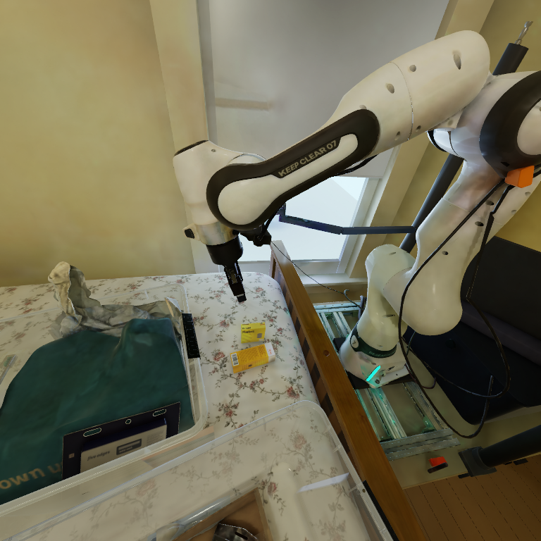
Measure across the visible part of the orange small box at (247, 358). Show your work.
True size ≈ 13.6 cm
Edge pixels: (231, 363), (273, 351)
Size in pixels = √((273 − 231)² + (363 − 351)²) = 44 px
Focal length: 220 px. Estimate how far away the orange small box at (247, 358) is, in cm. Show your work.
Distance from the camera = focal length × true size / size in pixels = 220 × 13.6 / 44 = 68.0 cm
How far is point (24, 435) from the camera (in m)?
0.384
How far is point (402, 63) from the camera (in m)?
0.296
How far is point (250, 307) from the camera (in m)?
0.905
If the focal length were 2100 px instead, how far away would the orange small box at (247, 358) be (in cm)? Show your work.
Distance from the camera = focal length × true size / size in pixels = 2100 × 13.6 / 44 = 649.1 cm
